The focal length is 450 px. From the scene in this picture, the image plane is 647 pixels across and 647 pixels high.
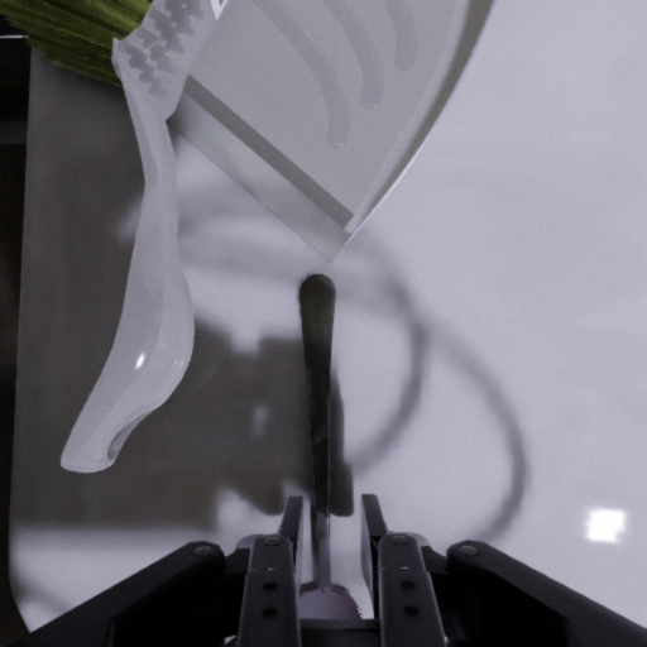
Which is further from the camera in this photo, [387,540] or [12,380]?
[12,380]

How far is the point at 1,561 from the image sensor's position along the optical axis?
109.5cm

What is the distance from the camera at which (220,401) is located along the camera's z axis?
189mm

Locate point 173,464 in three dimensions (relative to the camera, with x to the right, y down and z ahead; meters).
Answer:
(-0.063, 0.059, 0.189)

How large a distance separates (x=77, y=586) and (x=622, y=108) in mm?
304

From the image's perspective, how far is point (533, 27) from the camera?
18.8 cm

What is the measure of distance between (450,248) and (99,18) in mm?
153

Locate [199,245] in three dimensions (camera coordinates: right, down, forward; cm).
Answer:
(-5.2, -3.3, 19.0)

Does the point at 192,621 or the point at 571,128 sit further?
the point at 571,128

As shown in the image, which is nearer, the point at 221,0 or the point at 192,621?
the point at 192,621

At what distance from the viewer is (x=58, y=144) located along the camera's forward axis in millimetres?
190

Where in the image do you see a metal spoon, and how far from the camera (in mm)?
(330,607), 189 mm

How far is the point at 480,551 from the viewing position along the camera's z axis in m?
0.123

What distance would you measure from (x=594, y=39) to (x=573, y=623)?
0.212 metres

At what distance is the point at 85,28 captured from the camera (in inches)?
5.89

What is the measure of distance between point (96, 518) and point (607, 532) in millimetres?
212

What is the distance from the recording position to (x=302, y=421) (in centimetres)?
18.8

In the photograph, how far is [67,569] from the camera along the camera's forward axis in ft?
0.623
